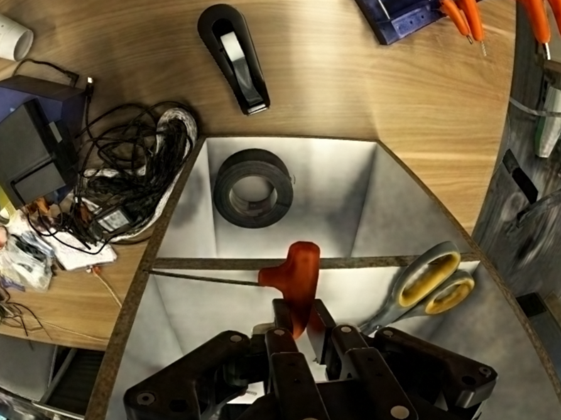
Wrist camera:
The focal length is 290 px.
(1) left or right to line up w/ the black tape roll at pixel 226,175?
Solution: Left.
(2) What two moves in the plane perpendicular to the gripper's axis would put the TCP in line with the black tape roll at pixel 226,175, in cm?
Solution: 6.0 cm to the left, 8.3 cm up.
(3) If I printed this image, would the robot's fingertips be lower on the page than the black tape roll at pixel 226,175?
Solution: Yes.
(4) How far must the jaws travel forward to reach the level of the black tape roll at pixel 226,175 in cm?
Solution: 29.0 cm.
